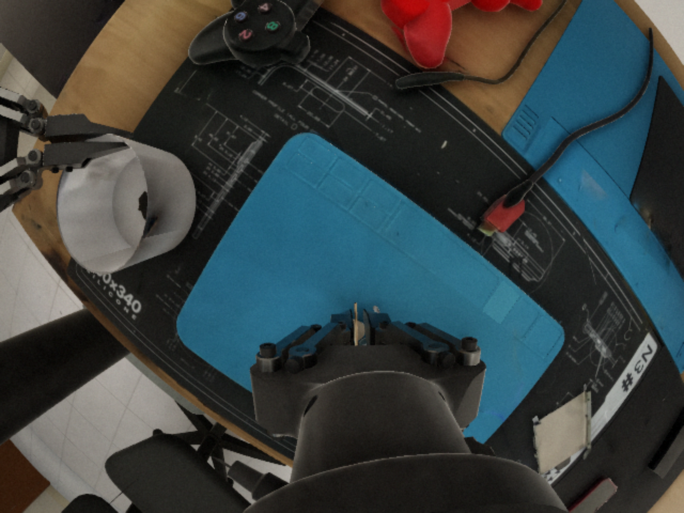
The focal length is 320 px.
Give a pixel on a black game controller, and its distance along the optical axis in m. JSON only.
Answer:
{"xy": [275, 22], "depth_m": 0.171}

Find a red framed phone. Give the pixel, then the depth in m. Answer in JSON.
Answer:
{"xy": [594, 499], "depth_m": 0.265}

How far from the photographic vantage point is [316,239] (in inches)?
9.18

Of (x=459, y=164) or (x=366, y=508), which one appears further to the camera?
(x=459, y=164)

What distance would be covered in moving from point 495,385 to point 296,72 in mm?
311

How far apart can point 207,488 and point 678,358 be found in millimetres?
1066

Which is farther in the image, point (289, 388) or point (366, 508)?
point (289, 388)

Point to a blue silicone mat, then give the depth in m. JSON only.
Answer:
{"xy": [604, 173], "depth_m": 0.228}

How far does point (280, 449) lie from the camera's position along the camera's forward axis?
0.26 m

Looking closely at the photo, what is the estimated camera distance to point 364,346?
138 mm

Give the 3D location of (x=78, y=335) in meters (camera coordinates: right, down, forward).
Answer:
(-0.449, 0.134, 0.407)

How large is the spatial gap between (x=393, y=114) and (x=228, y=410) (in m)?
0.28

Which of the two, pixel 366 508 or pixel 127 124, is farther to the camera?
pixel 127 124

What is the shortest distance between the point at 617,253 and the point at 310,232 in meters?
0.30

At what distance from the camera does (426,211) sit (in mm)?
233

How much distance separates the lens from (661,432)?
267 millimetres

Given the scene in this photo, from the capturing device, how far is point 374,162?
229 millimetres

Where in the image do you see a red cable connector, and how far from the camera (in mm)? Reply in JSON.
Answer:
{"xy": [497, 211], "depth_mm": 218}

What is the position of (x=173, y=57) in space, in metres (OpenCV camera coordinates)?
(-0.149, -0.177, 0.219)

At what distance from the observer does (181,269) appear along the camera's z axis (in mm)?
239

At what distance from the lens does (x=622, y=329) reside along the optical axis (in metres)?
0.25
